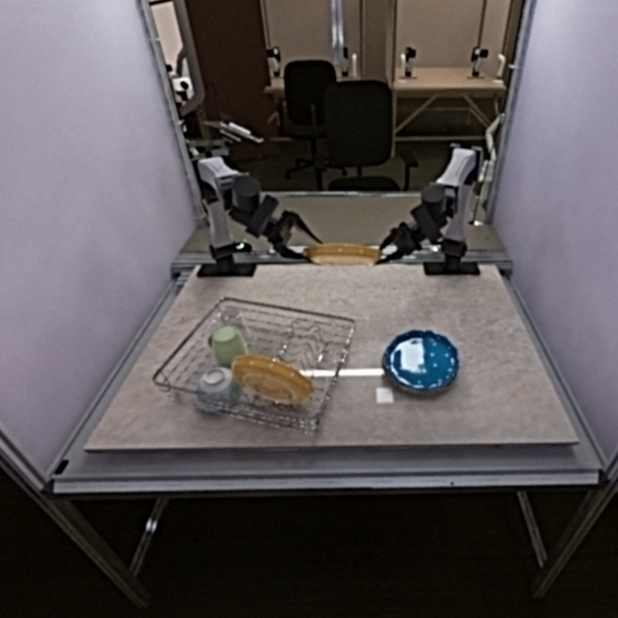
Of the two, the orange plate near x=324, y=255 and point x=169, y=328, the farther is point x=169, y=328.
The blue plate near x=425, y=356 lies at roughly forty-one inches from the camera.
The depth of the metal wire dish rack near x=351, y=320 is forty-two inches.
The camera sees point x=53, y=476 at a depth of forty inches.
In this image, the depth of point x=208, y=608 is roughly fifty-six inches.
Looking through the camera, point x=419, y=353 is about forty-one inches away.
